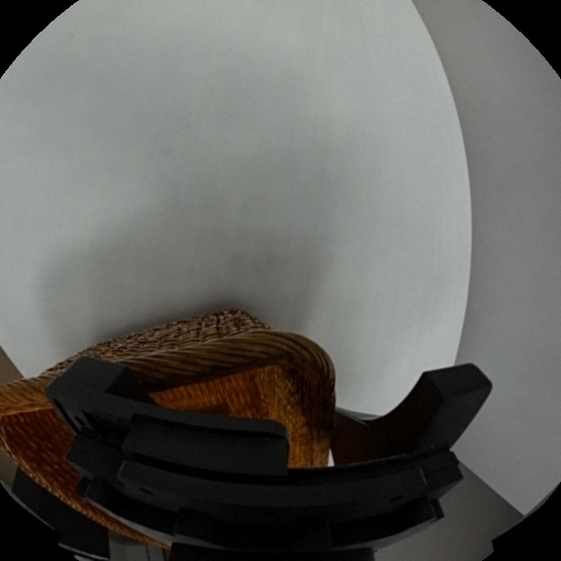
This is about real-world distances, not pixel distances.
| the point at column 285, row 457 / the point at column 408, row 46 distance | 36.1 centimeters |
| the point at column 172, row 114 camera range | 11.5 centimeters |
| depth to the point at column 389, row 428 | 6.0 centimeters |
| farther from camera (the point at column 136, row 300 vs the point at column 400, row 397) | the point at column 400, row 397 |
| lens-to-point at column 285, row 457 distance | 3.1 centimeters |
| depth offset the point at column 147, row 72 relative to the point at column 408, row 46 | -5.7 centimeters |
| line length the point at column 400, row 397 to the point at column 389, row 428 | 36.8 centimeters |
